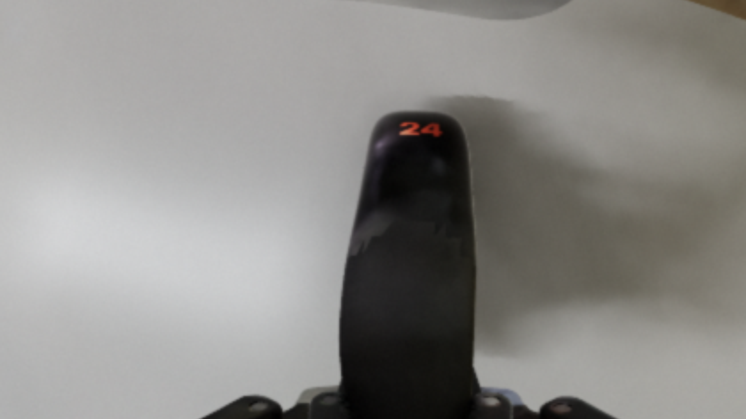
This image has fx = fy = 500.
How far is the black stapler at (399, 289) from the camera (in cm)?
14.7
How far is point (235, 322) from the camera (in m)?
0.232
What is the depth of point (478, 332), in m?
0.232
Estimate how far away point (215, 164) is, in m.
0.225
